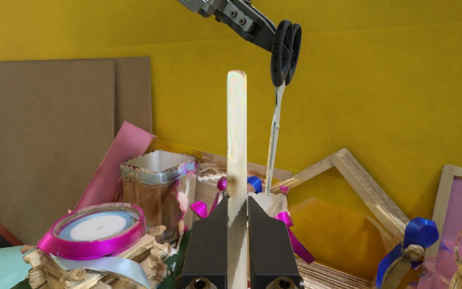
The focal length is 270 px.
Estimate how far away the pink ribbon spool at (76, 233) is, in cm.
30.7
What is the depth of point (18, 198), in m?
0.89
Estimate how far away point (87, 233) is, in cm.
31.8
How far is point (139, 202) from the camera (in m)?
0.42
